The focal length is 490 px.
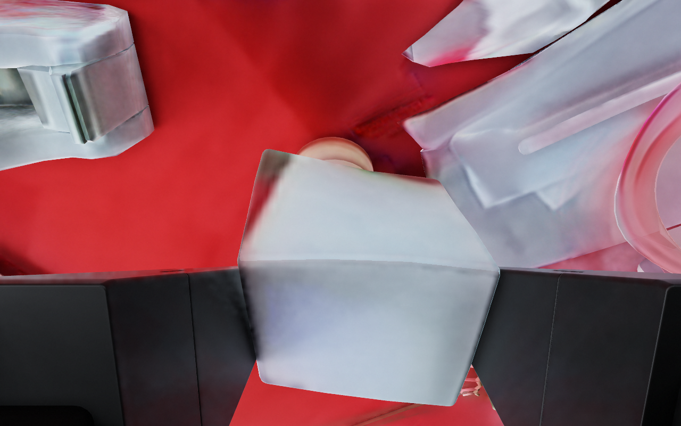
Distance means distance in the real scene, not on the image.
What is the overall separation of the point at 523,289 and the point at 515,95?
0.111m

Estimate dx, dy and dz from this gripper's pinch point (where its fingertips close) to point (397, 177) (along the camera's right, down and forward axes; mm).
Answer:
(9, -27, 3)

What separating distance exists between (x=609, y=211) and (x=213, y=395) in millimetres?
193

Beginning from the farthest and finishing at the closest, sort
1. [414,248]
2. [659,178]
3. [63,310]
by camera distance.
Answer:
1. [659,178]
2. [414,248]
3. [63,310]

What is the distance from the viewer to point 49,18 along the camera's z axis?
0.161 meters

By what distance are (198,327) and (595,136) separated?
183mm

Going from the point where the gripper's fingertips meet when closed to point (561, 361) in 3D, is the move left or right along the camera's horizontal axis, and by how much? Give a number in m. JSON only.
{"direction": "right", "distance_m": 0.026}

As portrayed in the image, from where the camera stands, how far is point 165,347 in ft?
0.218

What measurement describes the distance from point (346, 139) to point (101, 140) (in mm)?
94

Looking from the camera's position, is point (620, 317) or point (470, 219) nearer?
point (620, 317)

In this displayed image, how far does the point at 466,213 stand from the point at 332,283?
14.6 centimetres

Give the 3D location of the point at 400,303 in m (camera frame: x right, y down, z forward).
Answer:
(0.012, 0.018, 0.096)

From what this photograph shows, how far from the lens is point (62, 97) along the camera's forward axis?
0.158m

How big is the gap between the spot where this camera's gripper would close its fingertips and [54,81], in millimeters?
116

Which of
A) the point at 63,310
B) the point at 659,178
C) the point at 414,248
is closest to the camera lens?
the point at 63,310

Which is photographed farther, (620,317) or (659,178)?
(659,178)

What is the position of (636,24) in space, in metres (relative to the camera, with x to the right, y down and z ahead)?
(0.099, -0.063, 0.165)

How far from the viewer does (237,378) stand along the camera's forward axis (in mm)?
97

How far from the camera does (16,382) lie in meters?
0.056

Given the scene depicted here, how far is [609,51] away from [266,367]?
0.156m

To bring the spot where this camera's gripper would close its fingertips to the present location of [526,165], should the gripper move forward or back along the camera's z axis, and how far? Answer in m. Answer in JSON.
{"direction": "forward", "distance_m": 0.081}

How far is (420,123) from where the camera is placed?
173 mm

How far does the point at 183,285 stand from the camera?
0.234ft

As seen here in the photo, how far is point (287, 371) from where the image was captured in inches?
4.30

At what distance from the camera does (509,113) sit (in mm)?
184

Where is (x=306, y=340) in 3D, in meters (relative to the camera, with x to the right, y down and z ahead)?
(-0.007, 0.027, 0.103)

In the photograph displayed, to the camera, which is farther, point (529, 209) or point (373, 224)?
point (529, 209)
